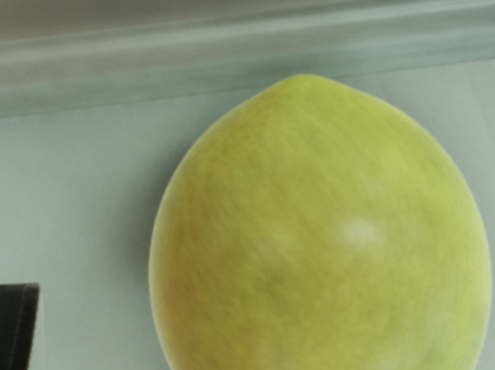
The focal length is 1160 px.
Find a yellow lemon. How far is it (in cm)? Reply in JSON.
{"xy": [315, 256], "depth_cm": 17.0}
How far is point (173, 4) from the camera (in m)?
0.210
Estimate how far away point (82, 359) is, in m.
0.235
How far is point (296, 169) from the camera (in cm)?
17.5
